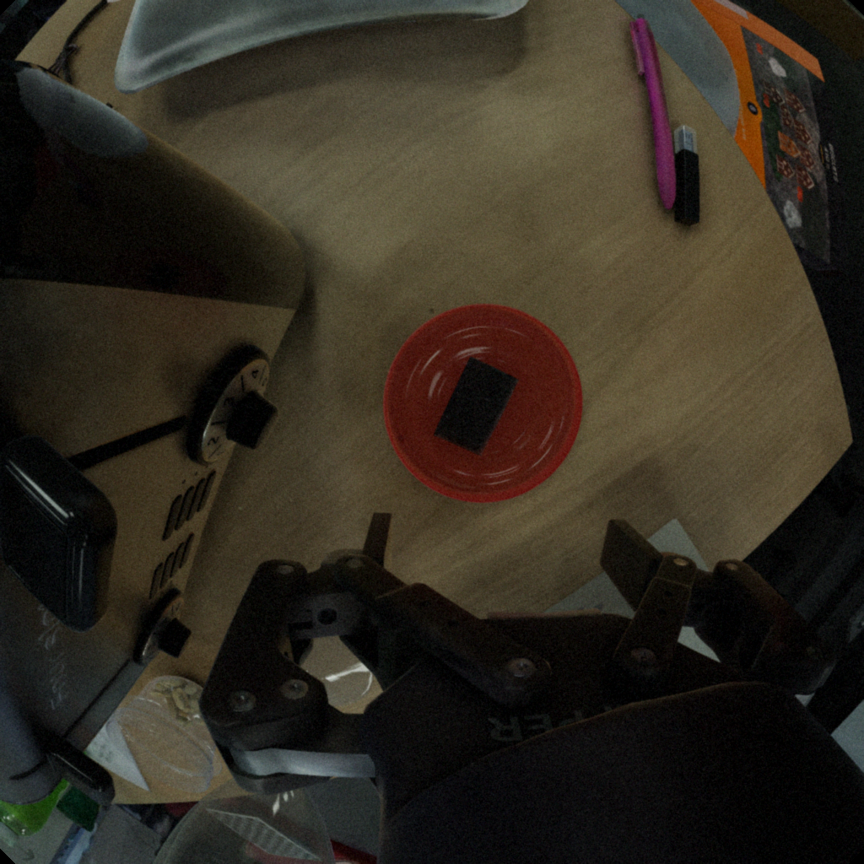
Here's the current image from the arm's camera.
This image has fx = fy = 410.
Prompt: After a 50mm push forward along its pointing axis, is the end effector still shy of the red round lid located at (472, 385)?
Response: no

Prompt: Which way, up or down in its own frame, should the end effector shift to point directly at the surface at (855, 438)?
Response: up

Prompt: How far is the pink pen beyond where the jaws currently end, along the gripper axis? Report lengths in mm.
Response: 25

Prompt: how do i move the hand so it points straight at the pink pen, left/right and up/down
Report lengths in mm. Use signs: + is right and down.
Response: (+95, -211)

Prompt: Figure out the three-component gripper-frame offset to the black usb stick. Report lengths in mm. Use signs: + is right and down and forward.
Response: (+106, -158, +24)

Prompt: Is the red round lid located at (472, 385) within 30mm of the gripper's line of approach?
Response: no

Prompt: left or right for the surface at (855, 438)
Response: right

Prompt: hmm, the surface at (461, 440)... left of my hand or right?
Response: left

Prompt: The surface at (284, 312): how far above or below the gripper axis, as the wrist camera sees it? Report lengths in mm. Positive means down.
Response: -89

